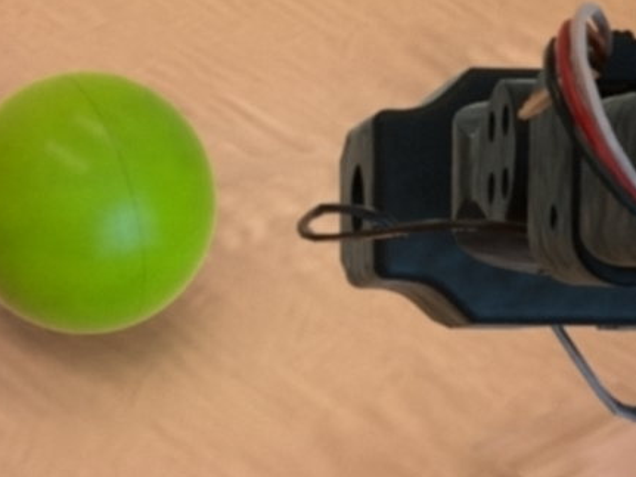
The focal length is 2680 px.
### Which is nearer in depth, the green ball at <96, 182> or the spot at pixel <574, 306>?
spot at pixel <574, 306>

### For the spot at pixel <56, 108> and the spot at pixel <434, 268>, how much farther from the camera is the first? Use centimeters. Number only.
11.8

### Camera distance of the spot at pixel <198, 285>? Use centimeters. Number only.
66.0

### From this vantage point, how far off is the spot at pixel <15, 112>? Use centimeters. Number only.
61.3

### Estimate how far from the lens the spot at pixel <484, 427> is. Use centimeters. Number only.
63.1

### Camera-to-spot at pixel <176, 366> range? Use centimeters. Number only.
63.6

